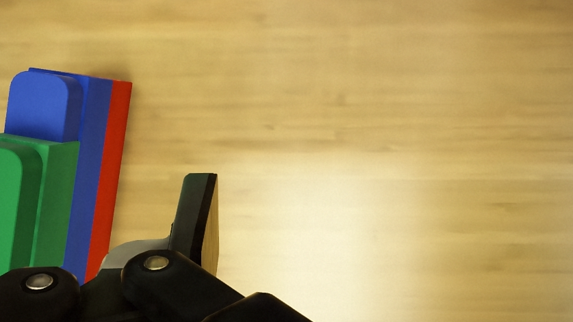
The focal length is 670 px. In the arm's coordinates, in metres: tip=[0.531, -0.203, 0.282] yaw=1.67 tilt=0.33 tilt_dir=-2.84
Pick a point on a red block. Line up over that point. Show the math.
Red block: at (118, 106)
Going straight down, the gripper lands at: (350, 143)
Error right in the image ≈ -0.133 m
Error up in the image ≈ 0.021 m
Image right, in the arm's axes = (cos(yaw), sin(yaw)) = (cos(1.67), sin(1.67)) = (-0.099, 0.995)
Image up, in the arm's axes = (-sin(yaw), cos(yaw)) = (-0.995, -0.099)
Move = error right × image right + error up × image up = -0.133 × (-0.099, 0.995) + 0.021 × (-0.995, -0.099) = (-0.008, -0.134) m
Target = tip + move = (0.531, -0.203) + (-0.008, -0.134) = (0.523, -0.337) m
Length of the move = √((-0.008)² + (-0.134)²) = 0.134 m
Lined up before moving (within 0.02 m)? 0.134 ≥ 0.02, so no
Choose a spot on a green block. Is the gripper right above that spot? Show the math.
Green block: at (7, 232)
Going straight down, the gripper lands at: (350, 143)
Error right in the image ≈ -0.145 m
Error up in the image ≈ -0.030 m
Image right, in the arm's axes = (cos(yaw), sin(yaw)) = (cos(1.67), sin(1.67)) = (-0.099, 0.995)
Image up, in the arm's axes = (-sin(yaw), cos(yaw)) = (-0.995, -0.099)
Move = error right × image right + error up × image up = -0.145 × (-0.099, 0.995) + (-0.030) × (-0.995, -0.099) = (0.044, -0.141) m
Target = tip + move = (0.531, -0.203) + (0.044, -0.141) = (0.575, -0.344) m
Length of the move = √(0.044² + (-0.141)²) = 0.148 m
Lined up (within 0.02 m)? 0.148 ≥ 0.02, so no
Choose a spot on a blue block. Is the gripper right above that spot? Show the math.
Blue block: at (70, 102)
Going straight down, the gripper lands at: (350, 143)
Error right in the image ≈ -0.133 m
Error up in the image ≈ 0.023 m
Image right, in the arm's axes = (cos(yaw), sin(yaw)) = (cos(1.67), sin(1.67)) = (-0.099, 0.995)
Image up, in the arm's axes = (-sin(yaw), cos(yaw)) = (-0.995, -0.099)
Move = error right × image right + error up × image up = -0.133 × (-0.099, 0.995) + 0.023 × (-0.995, -0.099) = (-0.010, -0.135) m
Target = tip + move = (0.531, -0.203) + (-0.010, -0.135) = (0.521, -0.338) m
Length of the move = √((-0.010)² + (-0.135)²) = 0.135 m
Lined up (within 0.02 m)? 0.135 ≥ 0.02, so no
